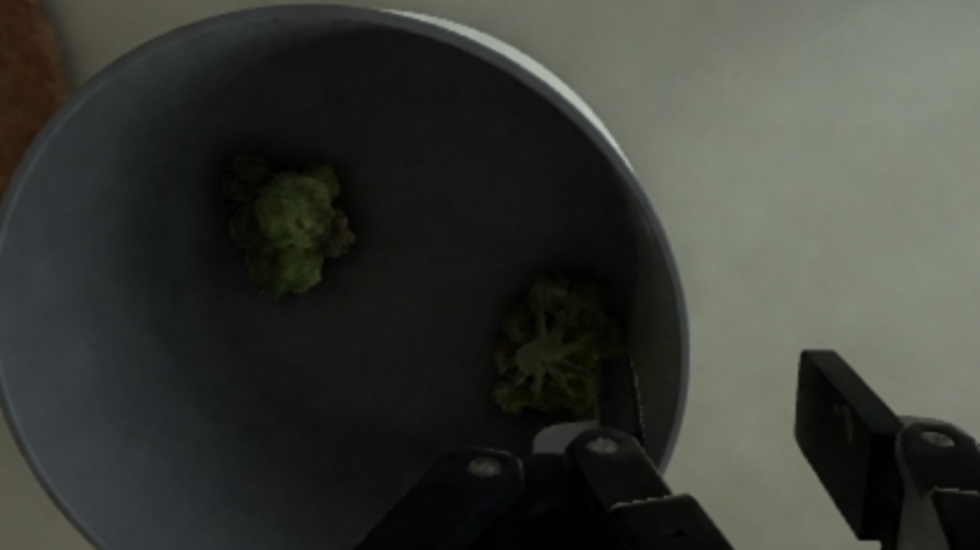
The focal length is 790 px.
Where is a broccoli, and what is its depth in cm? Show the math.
Location: (527, 326)
Edges: (545, 410), (575, 281)
Apparent size = √((575 - 545)² + (410 - 281)²) = 132 px
True size ≈ 5.6 cm
Distance from the camera = focal length · true size / apparent size = 790 · 5.6 / 132 = 33.5 cm
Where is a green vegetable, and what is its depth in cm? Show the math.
Location: (279, 241)
Edges: (273, 170), (307, 289)
Apparent size = √((307 - 273)² + (289 - 170)²) = 124 px
True size ≈ 4.8 cm
Distance from the camera = focal length · true size / apparent size = 790 · 4.8 / 124 = 30.6 cm
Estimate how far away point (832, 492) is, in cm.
14.9
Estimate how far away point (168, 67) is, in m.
0.22
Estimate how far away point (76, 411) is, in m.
0.25
